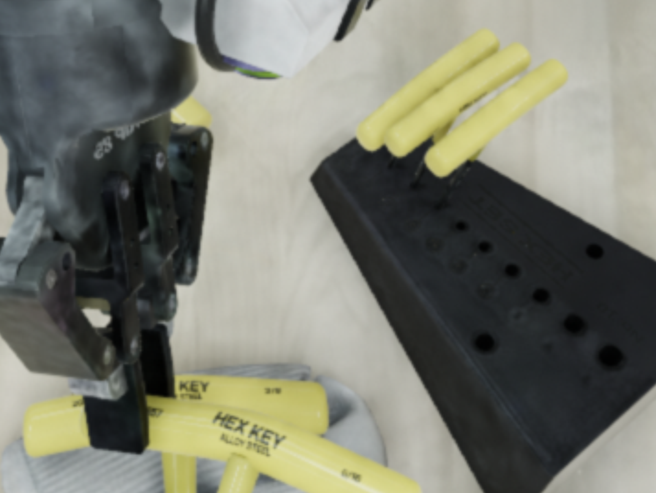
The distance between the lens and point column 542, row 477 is 60.8 cm.
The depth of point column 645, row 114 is 75.7 cm.
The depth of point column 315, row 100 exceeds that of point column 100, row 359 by 27.4 cm.
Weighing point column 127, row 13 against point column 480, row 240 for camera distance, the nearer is point column 127, row 13.
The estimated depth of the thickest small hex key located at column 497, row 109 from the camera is 58.9 cm.
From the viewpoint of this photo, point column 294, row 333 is 66.8 cm away.
